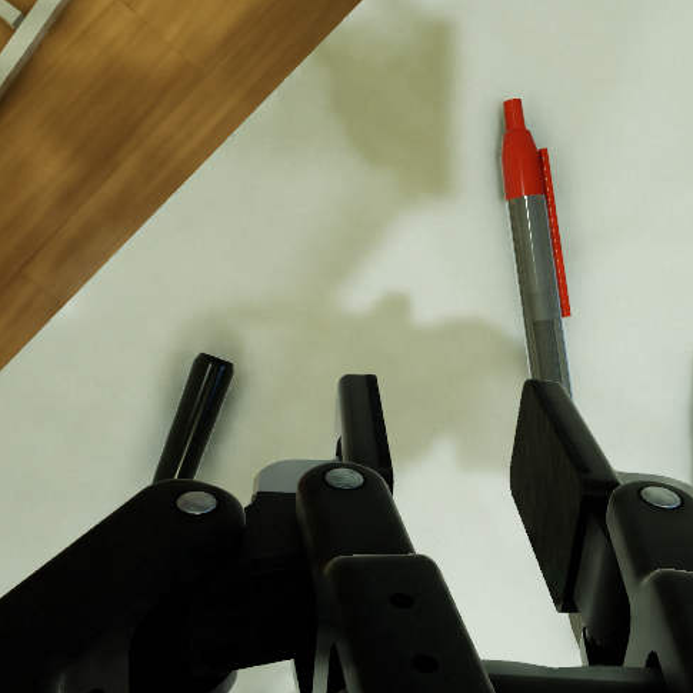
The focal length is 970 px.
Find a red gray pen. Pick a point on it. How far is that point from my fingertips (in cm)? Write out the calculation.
Where the fingertips would meet: pixel (443, 422), depth ≈ 17.0 cm
Red gray pen: pixel (526, 219), depth ≈ 24.7 cm
Ahead = object depth − fingertip depth = 24.7 − 17.0 = 7.7 cm
Right of the fingertips ≈ 3.3 cm
Down from the fingertips ≈ -4.5 cm
Total distance = √(ahead² + right² + down²) = √(7.7² + 3.3² + (-4.5)²) = 9.5 cm
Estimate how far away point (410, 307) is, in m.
0.25
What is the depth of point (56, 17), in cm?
100.2
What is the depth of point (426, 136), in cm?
25.9
